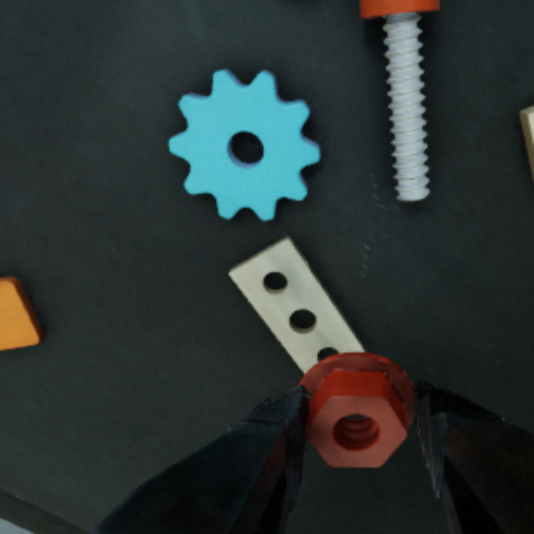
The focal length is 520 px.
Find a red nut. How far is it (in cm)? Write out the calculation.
Pixel: (365, 383)
Edge pixels: (356, 352), (356, 467)
Apparent size = 467 - 352 = 115 px
Physical size ≈ 3.1 cm
Distance from the camera = focal length * physical size / apparent size = 520 * 3.1 / 115 = 14.0 cm
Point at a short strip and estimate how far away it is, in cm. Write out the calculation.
Pixel: (316, 337)
Edge pixels: (271, 329), (327, 291)
Apparent size = sqrt((327 - 271)^2 + (329 - 291)^2) = 68 px
Physical size ≈ 3.0 cm
Distance from the camera = focal length * physical size / apparent size = 520 * 3.0 / 68 = 22.9 cm
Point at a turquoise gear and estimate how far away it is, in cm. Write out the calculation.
Pixel: (215, 178)
Edge pixels: (169, 144), (317, 144)
Apparent size = 317 - 169 = 148 px
Physical size ≈ 5.3 cm
Distance from the camera = focal length * physical size / apparent size = 520 * 5.3 / 148 = 18.6 cm
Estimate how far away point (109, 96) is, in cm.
19.0
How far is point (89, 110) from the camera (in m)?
0.192
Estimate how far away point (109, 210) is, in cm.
20.9
